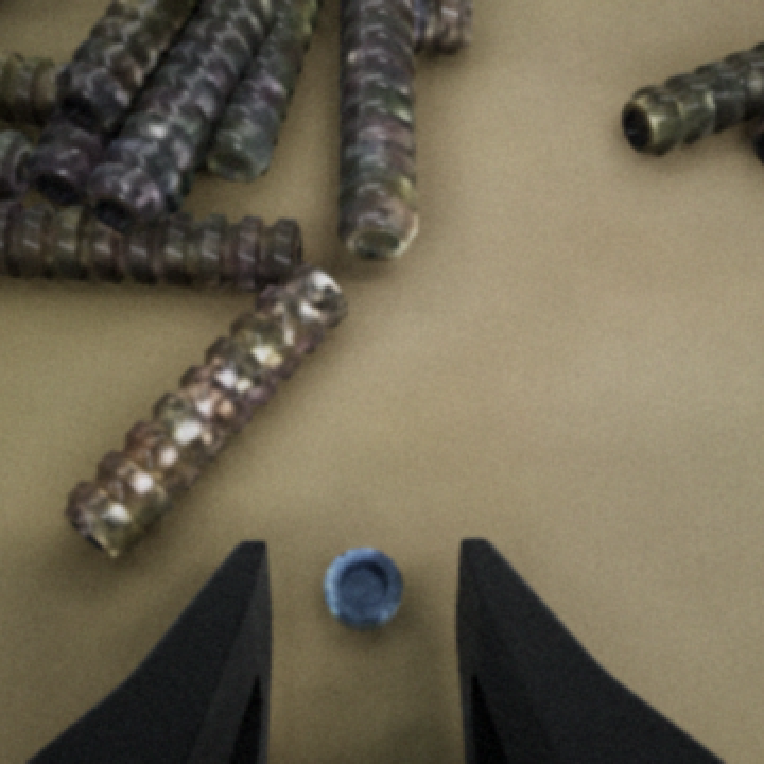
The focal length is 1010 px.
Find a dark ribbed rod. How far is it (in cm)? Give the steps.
Pixel: (187, 109)
Edge pixels: (148, 89), (213, 127)
Span in the image = sqrt((213 - 148)^2 + (127 - 89)^2) = 75 px
Real span: about 1.2 cm
Depth = focal length * real span / span in the image = 1010 * 1.2 / 75 = 16.2 cm
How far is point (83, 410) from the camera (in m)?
0.15
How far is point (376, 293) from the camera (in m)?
0.16
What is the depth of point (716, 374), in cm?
15.2
